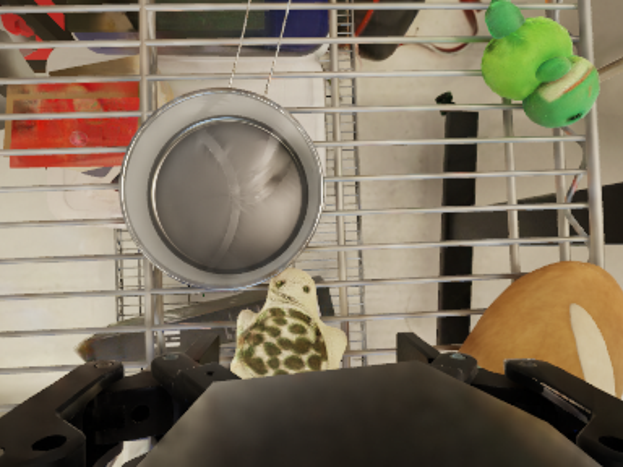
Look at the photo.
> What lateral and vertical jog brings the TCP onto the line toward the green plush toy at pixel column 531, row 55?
0.114 m to the right, 0.145 m up
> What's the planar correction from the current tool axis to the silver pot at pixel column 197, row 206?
0.059 m to the left, 0.070 m up
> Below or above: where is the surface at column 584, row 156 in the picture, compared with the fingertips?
above
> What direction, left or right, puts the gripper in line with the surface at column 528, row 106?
right
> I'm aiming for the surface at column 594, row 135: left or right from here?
right
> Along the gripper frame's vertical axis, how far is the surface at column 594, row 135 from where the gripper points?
0.112 m up
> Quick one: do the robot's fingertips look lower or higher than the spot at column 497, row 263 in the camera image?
lower
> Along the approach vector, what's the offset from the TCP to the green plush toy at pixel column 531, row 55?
0.010 m
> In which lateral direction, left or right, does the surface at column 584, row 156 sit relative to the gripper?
right
